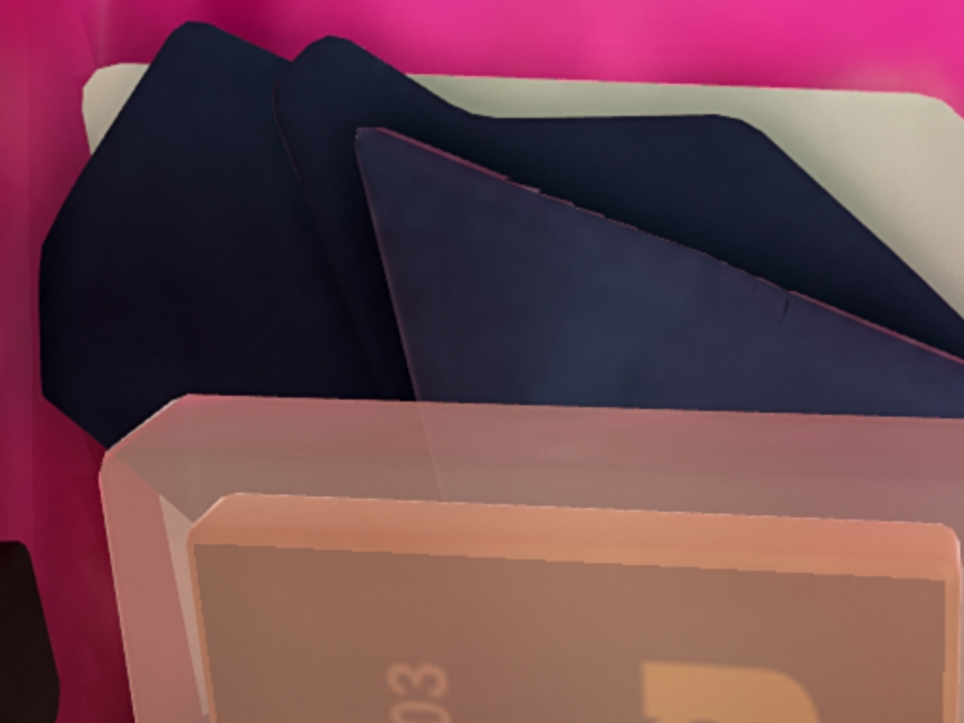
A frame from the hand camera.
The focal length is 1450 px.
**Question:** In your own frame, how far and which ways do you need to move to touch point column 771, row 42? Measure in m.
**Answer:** 0.014 meters right / 0.030 meters up / 0.030 meters forward

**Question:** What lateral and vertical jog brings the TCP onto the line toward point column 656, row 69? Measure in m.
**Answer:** 0.005 meters right / 0.028 meters up

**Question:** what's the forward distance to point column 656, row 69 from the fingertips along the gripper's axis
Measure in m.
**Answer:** 0.031 meters

